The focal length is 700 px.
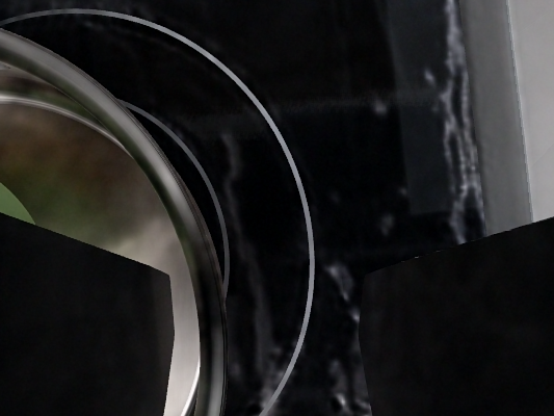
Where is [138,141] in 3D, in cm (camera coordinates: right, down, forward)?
(-1.9, -0.9, 9.7)

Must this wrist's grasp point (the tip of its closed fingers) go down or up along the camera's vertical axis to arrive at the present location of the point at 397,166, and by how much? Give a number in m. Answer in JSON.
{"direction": "up", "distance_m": 0.021}

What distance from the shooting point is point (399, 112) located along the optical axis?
0.122 m

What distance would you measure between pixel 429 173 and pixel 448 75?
1.7cm

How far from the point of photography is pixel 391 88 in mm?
122

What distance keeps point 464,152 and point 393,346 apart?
0.052 metres

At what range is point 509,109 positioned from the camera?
4.72 inches

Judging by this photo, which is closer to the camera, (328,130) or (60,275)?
(60,275)

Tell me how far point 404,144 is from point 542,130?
0.080 feet

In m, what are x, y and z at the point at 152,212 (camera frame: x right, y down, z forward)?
(-0.022, 0.001, 0.125)

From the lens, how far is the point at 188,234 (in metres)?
0.096

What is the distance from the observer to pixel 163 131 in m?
0.126

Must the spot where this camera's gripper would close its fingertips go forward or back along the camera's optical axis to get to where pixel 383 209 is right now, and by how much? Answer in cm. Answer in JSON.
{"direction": "forward", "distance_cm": 2.1}

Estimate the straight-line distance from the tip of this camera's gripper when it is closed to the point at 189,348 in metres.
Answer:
0.030

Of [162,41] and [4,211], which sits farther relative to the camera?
[162,41]

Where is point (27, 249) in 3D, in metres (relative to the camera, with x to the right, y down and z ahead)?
(-0.015, 0.002, 0.041)

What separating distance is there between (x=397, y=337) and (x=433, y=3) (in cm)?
6.7

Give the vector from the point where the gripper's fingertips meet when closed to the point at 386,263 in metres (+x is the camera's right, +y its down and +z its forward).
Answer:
(0.020, -0.004, 0.021)

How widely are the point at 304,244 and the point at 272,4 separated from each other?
0.140 ft

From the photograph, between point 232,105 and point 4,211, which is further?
point 232,105

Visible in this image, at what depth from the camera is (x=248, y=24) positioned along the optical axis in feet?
0.408

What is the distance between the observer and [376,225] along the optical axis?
0.401 feet

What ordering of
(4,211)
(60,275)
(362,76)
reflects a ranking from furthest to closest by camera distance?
(362,76) → (4,211) → (60,275)

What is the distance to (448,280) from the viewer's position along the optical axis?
0.059 metres

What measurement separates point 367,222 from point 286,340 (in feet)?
0.083

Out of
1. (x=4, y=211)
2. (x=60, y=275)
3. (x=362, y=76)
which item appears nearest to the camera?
(x=60, y=275)

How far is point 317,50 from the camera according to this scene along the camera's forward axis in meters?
0.123
